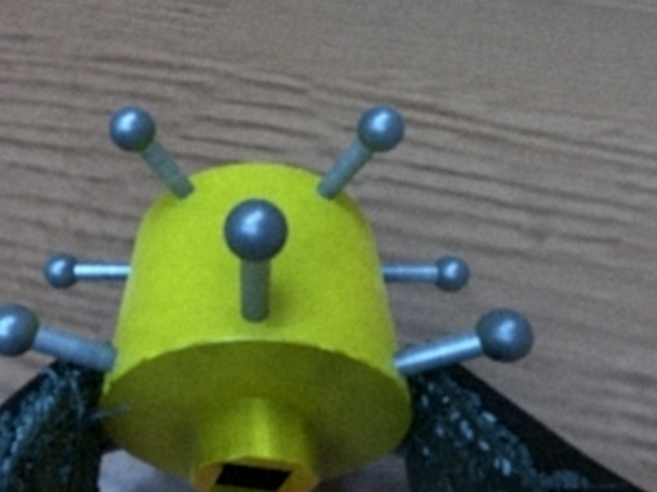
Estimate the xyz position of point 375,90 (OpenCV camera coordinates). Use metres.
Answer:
(0.015, -0.058, 0.203)

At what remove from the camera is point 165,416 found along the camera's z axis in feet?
0.25

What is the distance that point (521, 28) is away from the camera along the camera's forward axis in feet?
0.77

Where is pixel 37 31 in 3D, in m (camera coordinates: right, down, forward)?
(-0.122, -0.090, 0.203)

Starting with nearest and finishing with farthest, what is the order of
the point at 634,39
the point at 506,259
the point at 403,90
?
the point at 506,259
the point at 403,90
the point at 634,39

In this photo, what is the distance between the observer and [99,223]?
0.15m

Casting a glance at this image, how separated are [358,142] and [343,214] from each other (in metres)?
0.01

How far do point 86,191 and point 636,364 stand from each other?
161mm

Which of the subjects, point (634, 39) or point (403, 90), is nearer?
point (403, 90)

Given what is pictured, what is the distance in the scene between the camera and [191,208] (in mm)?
82

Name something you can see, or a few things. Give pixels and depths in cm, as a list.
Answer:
- yellow cylinder (230,347): 6.4 cm

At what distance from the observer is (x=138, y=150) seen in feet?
0.25

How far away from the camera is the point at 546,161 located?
19.1cm

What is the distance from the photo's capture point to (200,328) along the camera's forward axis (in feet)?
0.21

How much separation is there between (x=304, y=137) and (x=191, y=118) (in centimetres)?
4.1

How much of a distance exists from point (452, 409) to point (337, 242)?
2.7 cm

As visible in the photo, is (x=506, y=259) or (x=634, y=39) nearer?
(x=506, y=259)

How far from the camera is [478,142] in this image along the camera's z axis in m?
0.19
